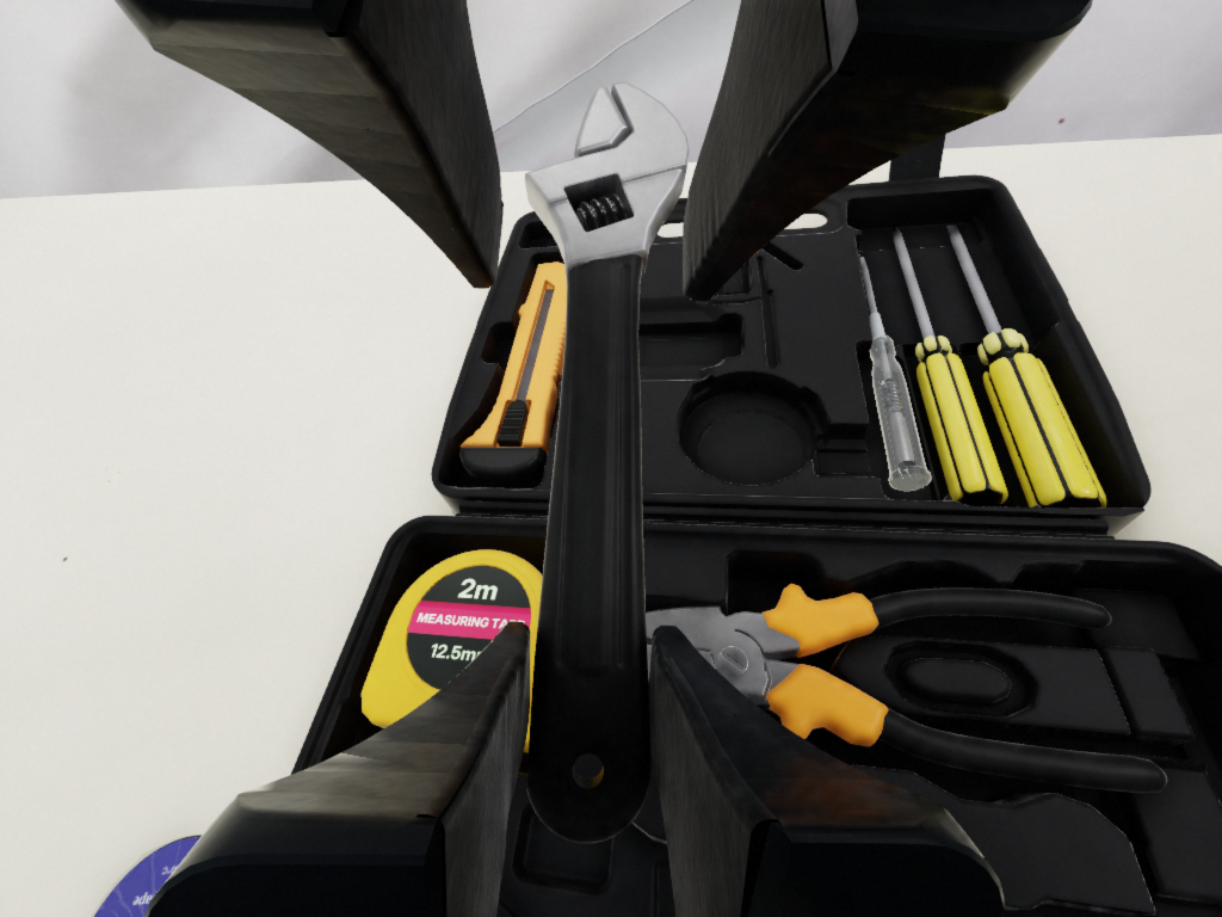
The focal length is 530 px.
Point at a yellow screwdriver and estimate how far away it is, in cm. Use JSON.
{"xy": [1018, 374], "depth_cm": 21.6}
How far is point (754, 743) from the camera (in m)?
0.070
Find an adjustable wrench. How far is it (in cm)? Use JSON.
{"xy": [602, 251], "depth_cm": 14.0}
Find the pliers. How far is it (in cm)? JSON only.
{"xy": [820, 697], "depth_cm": 15.2}
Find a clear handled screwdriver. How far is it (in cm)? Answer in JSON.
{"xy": [899, 402], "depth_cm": 21.4}
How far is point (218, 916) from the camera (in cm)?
4.4
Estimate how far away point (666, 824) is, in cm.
9.3
